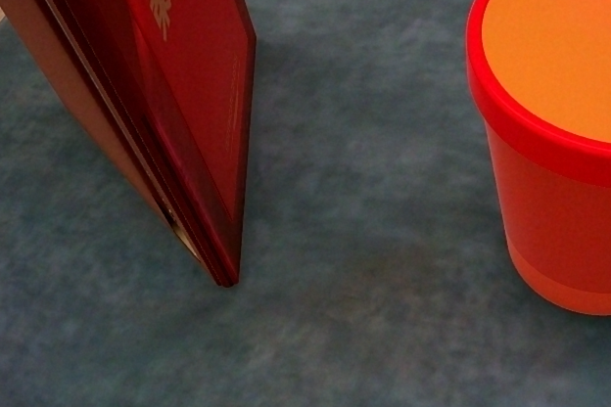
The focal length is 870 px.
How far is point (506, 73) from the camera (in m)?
0.28
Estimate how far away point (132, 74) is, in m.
0.28
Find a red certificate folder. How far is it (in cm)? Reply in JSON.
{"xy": [133, 40], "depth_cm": 28.3}
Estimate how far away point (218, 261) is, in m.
0.37
